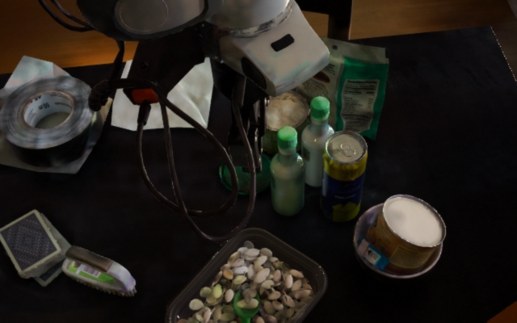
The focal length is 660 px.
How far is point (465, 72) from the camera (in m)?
1.120
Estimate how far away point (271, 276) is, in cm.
84.7
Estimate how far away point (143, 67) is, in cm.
59.6
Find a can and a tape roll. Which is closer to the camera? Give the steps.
Can: at (346, 195), depth ≈ 89.1 cm
Tape roll: at (77, 92), depth ≈ 106.2 cm
Depths: 89.1 < 106.2
Closer: can
